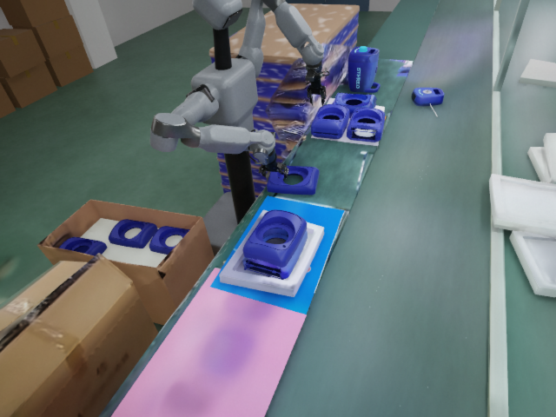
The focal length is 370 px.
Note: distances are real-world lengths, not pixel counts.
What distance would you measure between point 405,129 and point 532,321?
1.18 metres

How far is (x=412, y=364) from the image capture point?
1035 millimetres

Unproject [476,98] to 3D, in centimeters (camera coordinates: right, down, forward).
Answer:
(118.5, -65.6, 221.5)

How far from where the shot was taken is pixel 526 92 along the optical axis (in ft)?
7.31

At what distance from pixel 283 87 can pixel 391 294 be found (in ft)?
4.23

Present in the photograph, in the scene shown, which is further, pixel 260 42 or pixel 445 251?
pixel 260 42

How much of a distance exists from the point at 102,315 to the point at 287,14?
1.48 m

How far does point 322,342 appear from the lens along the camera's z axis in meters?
1.10

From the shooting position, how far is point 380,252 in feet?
4.44

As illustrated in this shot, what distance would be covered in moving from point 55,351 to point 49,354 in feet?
0.06

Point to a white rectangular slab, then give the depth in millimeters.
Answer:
[535,215], 1360 millimeters

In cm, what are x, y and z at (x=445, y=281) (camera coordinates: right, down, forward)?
(55.8, 24.2, 123.9)

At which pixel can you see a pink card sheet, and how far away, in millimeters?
(200, 362), 1057 millimeters

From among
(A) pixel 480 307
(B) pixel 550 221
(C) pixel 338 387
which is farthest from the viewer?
(B) pixel 550 221

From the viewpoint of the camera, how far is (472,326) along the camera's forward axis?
1.11 meters

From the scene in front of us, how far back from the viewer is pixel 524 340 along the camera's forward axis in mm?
1065

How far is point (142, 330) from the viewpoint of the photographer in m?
1.74

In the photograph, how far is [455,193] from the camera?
157.4cm

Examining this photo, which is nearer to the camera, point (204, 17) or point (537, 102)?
point (204, 17)

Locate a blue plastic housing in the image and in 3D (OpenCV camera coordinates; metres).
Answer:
(328,120), at (0.259, -0.449, 1.890)
